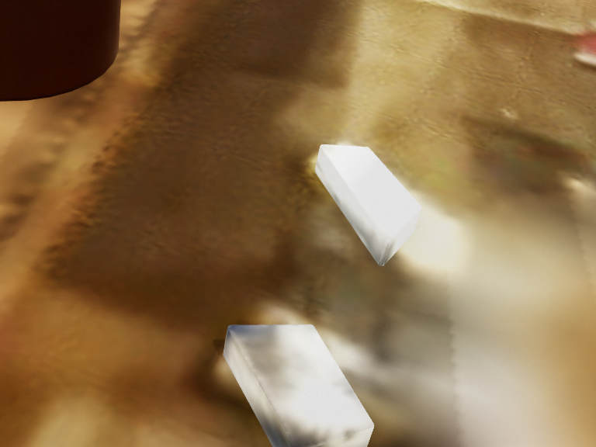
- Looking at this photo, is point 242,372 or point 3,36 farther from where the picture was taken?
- Point 3,36.
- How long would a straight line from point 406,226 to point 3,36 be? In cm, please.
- ~15.0 centimetres.
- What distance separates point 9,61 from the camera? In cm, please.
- ~31.7 centimetres.
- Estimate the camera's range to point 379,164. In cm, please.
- ~31.3 centimetres.
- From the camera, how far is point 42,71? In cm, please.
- ~32.5 centimetres.
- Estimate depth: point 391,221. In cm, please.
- ~29.1 centimetres.
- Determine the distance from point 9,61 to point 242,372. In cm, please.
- ~15.0 centimetres.
